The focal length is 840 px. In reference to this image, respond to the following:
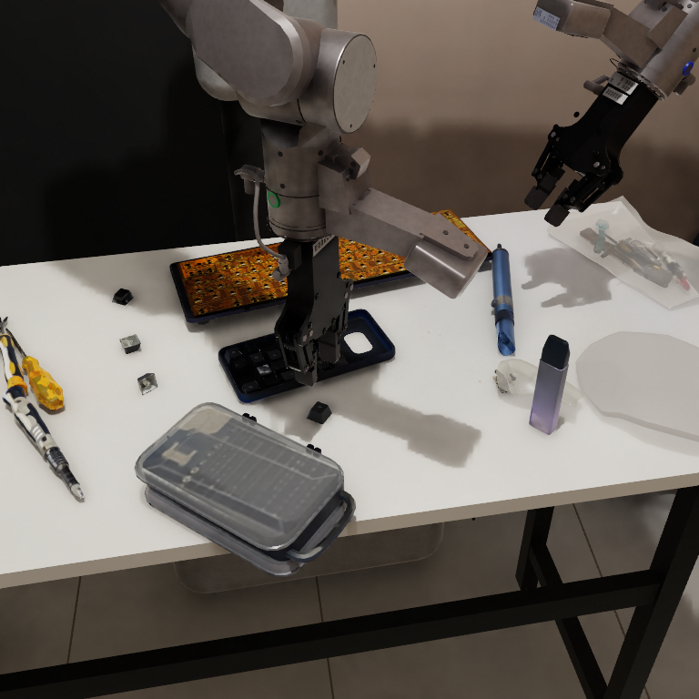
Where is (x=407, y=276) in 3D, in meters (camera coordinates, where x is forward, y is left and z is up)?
(0.949, -0.065, 0.082)

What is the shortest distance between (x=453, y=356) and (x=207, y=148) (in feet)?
3.087

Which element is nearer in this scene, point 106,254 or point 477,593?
point 477,593

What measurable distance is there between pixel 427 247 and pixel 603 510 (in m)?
1.196

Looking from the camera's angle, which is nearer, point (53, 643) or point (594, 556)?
point (53, 643)

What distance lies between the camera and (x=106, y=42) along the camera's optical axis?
1485 millimetres

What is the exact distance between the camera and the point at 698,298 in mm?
940

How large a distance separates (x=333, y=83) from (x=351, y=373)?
0.362m

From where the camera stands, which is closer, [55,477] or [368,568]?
[55,477]

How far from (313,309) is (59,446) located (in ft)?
0.933

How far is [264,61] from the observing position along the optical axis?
0.538 metres

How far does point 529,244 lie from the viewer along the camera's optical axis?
1.029m

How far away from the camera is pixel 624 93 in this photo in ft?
2.591

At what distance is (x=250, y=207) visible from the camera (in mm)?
1182

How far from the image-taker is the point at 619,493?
744mm

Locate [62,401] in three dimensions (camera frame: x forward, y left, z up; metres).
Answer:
(0.808, 0.275, -0.050)

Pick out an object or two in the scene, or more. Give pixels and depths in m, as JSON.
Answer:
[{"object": "blue cylinder", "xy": [502, 327], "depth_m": 0.875}, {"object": "translucent grey case", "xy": [294, 491], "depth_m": 0.675}, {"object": "orange keyboard circuit board", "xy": [260, 265], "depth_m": 0.973}]

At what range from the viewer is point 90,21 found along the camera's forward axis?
146.0cm
